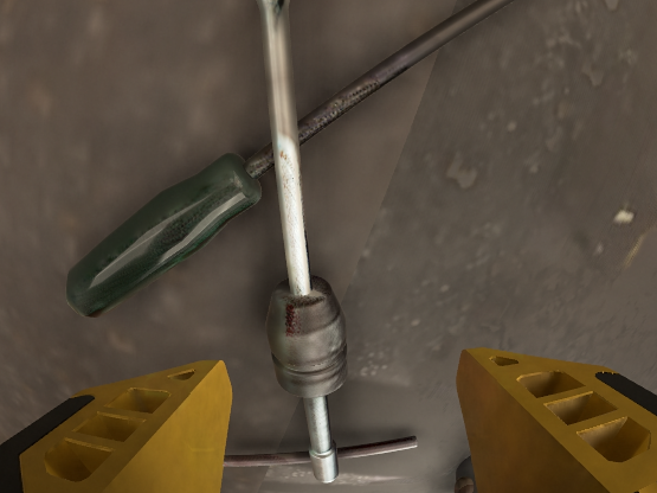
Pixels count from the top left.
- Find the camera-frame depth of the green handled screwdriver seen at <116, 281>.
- I'd say 88 mm.
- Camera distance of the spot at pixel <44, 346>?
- 124 mm from the camera.
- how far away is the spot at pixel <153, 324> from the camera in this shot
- 117 mm.
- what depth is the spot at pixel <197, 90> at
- About 85 mm.
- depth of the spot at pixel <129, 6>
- About 74 mm.
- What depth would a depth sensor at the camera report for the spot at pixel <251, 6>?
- That's 76 mm.
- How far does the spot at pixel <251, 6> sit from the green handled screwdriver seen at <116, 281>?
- Just about 75 mm.
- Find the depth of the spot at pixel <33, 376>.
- 133 mm.
